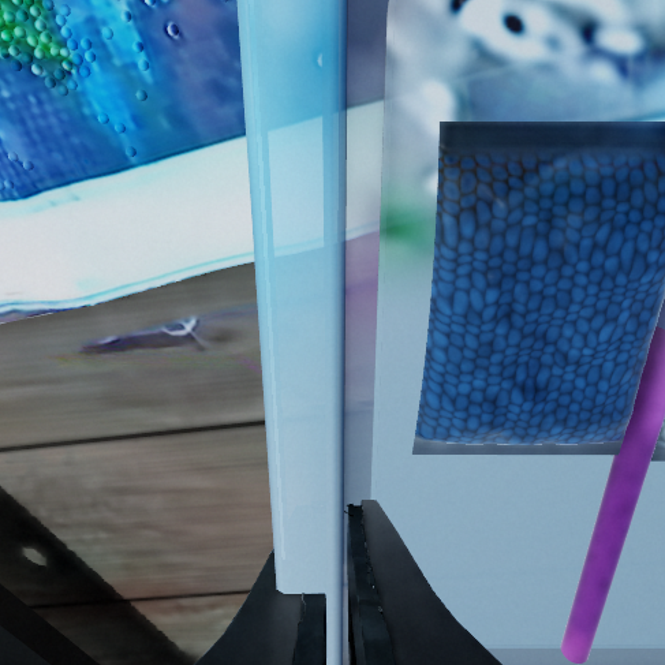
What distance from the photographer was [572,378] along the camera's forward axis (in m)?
0.110

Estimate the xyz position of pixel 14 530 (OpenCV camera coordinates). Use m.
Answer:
(-0.118, 0.074, 0.215)

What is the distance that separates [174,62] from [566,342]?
0.336 feet

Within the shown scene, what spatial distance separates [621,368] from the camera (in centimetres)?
11.0

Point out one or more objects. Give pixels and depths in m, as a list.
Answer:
- blue bead packet (537,235): 0.097 m

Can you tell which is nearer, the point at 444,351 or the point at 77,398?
the point at 444,351

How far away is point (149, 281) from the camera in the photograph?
0.155 m

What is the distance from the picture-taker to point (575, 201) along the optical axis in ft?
0.312

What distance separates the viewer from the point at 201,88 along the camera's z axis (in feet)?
0.431

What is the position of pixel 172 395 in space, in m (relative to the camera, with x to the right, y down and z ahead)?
(-0.050, 0.020, 0.181)

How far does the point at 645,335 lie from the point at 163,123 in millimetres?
113

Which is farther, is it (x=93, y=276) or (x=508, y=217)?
(x=93, y=276)

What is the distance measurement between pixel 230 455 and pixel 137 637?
0.372 feet

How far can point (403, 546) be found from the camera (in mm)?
78

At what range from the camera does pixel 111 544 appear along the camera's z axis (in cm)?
21.7

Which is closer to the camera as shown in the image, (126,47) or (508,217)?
(508,217)

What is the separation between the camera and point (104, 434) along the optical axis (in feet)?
0.624

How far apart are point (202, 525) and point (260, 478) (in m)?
0.032
